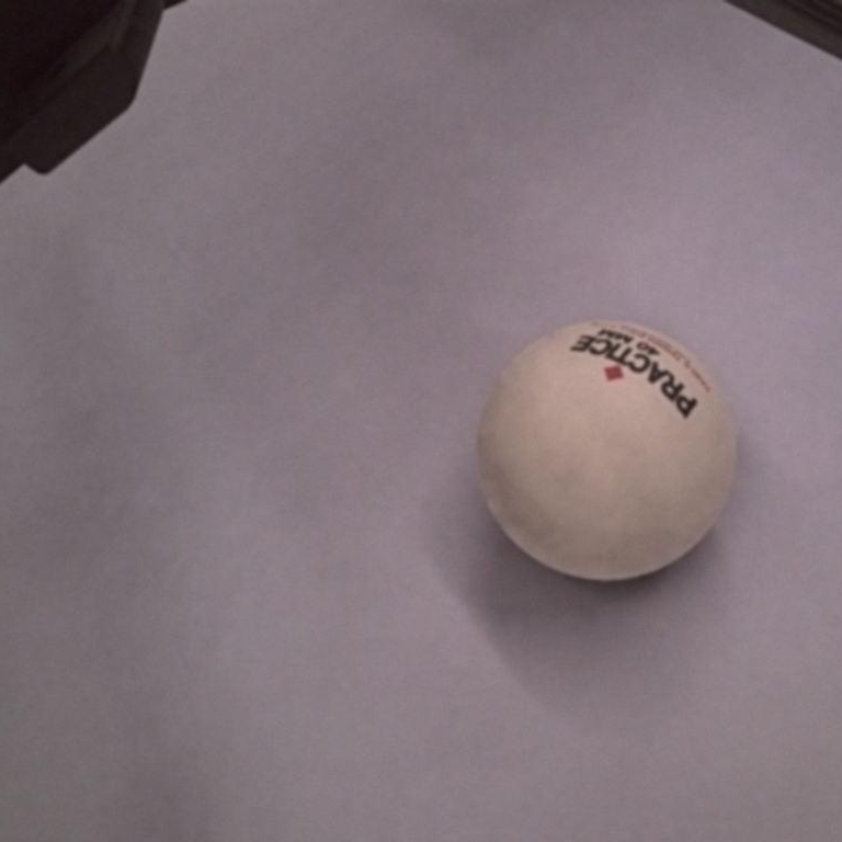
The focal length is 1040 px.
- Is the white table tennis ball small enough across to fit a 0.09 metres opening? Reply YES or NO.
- YES
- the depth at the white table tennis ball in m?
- around 0.144 metres
